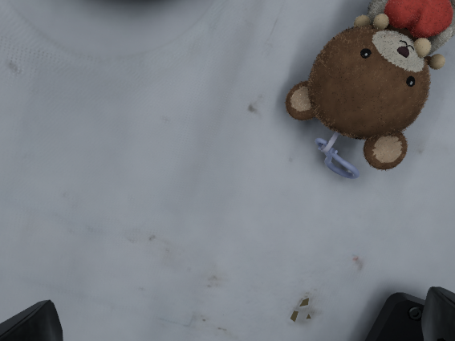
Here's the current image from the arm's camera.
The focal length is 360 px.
Is the target, pixel (335, 185), left or right of where the fingers are?
Answer: Right.
Along the tool's up/down axis, how far is pixel (64, 101) from the gripper's pointing line?
Answer: 2.1 centimetres up.
How far away from the viewer does pixel (64, 101) sit?
Answer: Approx. 23.3 centimetres.
Should you shift left or right to be lined up with pixel (64, 101)?
Answer: Left.
